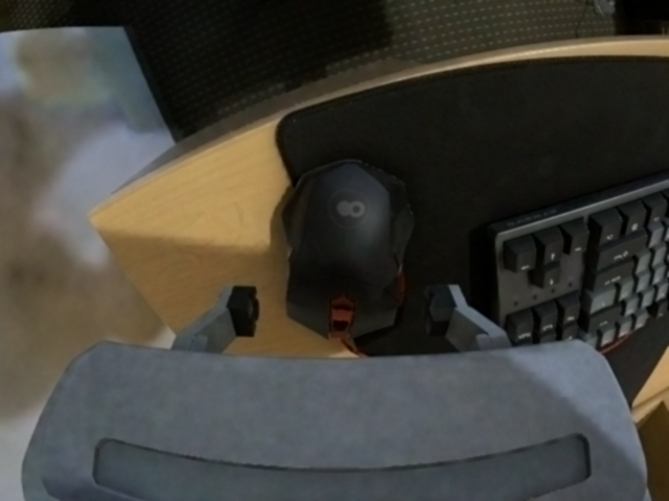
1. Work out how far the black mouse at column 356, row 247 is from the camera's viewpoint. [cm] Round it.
That's 15 centimetres.
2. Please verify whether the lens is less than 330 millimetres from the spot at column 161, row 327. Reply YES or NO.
NO
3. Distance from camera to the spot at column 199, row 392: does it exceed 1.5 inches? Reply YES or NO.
YES
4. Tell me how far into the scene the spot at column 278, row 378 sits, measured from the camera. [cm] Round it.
Close to 9 centimetres.
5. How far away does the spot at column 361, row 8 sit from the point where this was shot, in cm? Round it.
The spot at column 361, row 8 sits about 72 centimetres away.
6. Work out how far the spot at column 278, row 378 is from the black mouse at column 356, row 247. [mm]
Roughly 75 millimetres in a straight line.
